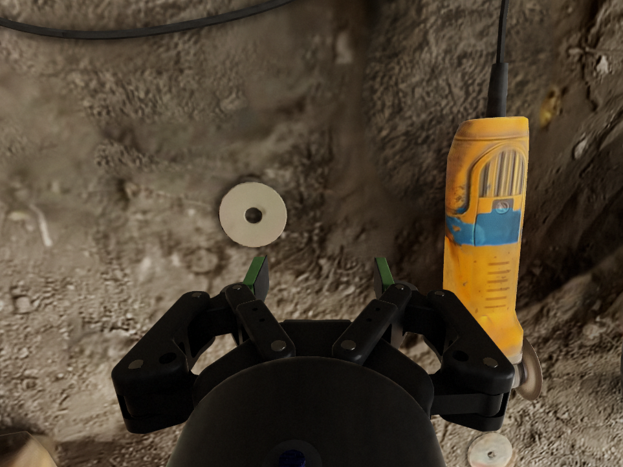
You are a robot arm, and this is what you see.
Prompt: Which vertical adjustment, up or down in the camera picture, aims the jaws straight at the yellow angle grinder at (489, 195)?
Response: up

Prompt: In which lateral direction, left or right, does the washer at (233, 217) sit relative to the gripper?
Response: left

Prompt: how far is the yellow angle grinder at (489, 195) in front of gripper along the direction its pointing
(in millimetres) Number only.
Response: 59

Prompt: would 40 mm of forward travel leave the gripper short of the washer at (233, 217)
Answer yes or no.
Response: yes

